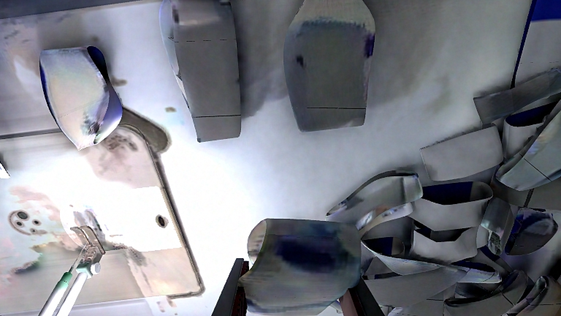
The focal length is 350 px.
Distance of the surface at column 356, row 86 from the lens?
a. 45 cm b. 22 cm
b
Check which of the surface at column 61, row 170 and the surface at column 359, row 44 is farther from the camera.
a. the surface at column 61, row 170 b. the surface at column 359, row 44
a
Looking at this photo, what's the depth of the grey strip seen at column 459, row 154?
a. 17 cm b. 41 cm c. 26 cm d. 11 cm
c
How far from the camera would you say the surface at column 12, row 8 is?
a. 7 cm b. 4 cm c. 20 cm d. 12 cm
c
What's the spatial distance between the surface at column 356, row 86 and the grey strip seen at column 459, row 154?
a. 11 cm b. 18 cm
a
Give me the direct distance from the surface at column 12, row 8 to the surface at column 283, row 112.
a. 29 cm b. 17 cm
b
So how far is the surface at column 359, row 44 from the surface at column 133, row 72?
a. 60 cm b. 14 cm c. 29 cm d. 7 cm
b
